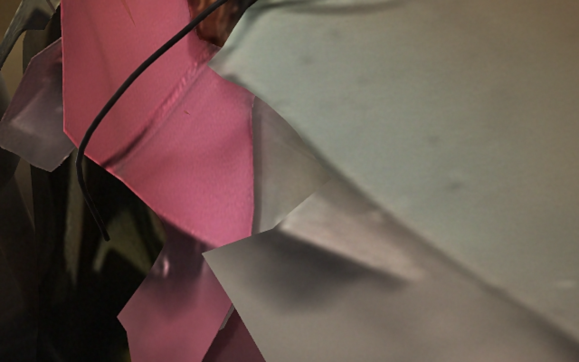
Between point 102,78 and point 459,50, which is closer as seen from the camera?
point 459,50

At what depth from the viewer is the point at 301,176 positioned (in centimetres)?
105.3

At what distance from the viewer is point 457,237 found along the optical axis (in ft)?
3.253

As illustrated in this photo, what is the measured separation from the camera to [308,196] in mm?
1010

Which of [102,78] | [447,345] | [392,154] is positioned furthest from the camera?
[102,78]

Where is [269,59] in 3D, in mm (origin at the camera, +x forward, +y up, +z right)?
(1047, 72, -12)

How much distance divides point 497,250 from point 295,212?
4.55 inches

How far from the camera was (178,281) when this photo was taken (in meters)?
1.115

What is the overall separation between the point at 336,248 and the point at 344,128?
7.7cm

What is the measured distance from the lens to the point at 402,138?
1027mm

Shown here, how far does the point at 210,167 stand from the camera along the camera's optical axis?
1.099m

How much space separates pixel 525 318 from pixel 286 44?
0.729 feet

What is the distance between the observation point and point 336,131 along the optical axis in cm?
102.8

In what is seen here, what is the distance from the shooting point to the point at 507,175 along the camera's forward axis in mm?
1013

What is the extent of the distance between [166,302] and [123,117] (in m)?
0.137

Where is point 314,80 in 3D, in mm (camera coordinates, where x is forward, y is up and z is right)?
(1042, 59, 15)

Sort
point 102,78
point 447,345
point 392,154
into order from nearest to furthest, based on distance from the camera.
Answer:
point 447,345
point 392,154
point 102,78

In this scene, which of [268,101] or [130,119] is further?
[130,119]

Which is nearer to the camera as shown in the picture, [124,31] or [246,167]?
[246,167]

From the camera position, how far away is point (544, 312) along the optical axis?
95.8 cm

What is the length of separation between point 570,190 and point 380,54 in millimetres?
140

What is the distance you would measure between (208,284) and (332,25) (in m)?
0.177

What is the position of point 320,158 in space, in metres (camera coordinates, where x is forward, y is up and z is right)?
(1.020, 0.013, 0.018)
